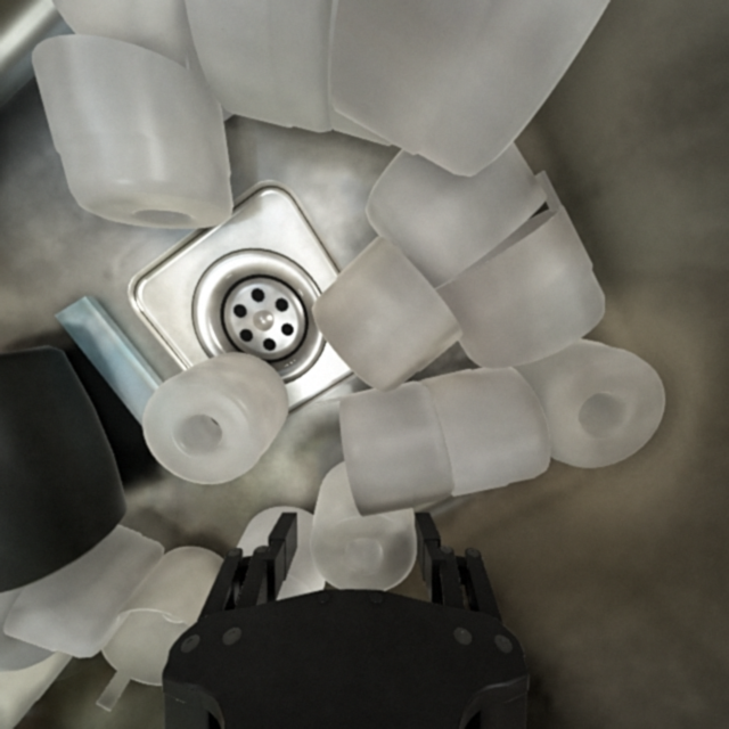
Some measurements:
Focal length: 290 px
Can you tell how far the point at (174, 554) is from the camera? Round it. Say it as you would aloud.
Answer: Eighteen centimetres
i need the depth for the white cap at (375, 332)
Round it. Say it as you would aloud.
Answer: Ten centimetres
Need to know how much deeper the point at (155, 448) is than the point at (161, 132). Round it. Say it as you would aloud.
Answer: Three centimetres
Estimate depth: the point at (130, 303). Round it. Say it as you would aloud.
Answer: Fifteen centimetres
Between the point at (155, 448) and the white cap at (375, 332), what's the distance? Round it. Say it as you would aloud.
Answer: Ten centimetres
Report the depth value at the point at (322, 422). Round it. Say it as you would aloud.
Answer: Sixteen centimetres
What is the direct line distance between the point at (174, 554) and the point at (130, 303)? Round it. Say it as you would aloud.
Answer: Fifteen centimetres
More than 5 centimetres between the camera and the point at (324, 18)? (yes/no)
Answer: Yes
